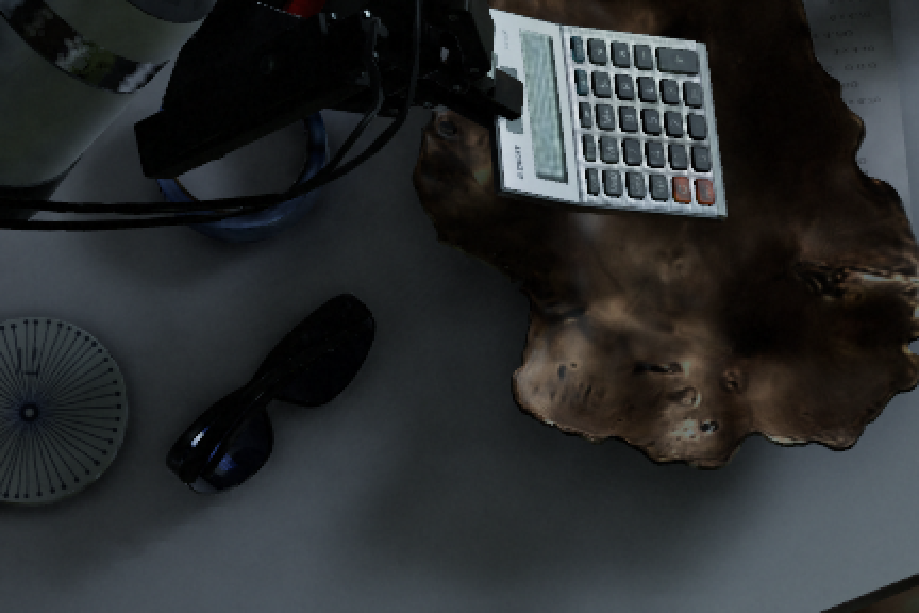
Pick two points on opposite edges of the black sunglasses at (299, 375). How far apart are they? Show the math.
Real size: about 13.2 cm
Edge pixels: (185, 484), (370, 309)
Apparent size = sqrt((370 - 185)^2 + (484 - 309)^2) = 255 px
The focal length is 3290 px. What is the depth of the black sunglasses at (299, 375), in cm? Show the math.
Distance from the camera = focal length * real size / apparent size = 3290 * 13.2 / 255 = 170.3 cm
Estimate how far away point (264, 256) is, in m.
1.782
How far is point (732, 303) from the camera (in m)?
1.760
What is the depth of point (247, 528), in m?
1.739
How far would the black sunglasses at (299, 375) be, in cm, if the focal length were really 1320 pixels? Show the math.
Distance from the camera = focal length * real size / apparent size = 1320 * 13.2 / 255 = 68.3 cm
